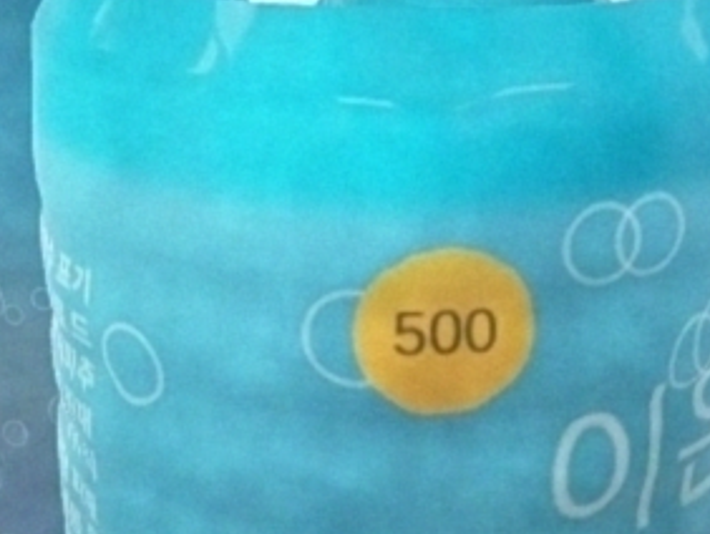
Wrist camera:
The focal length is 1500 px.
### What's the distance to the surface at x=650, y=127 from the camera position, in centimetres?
about 10.4 cm

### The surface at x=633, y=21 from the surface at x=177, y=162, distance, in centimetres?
about 3.3 cm

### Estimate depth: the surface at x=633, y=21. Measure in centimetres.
about 10.3 cm

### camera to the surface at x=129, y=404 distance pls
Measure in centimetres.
about 11.5 cm

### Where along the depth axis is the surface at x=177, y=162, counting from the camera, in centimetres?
about 10.5 cm

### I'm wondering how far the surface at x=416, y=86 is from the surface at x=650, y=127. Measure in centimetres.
about 1.7 cm

